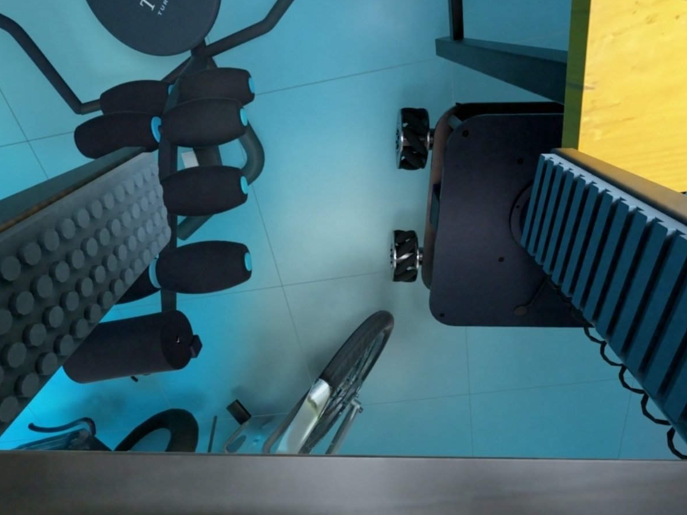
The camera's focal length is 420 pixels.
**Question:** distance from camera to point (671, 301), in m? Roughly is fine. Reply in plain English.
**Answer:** About 0.06 m.

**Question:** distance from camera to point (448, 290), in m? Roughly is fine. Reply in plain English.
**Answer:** About 0.96 m.

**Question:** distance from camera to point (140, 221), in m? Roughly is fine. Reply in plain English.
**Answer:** About 0.09 m.

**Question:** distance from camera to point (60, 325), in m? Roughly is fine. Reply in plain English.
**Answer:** About 0.06 m.

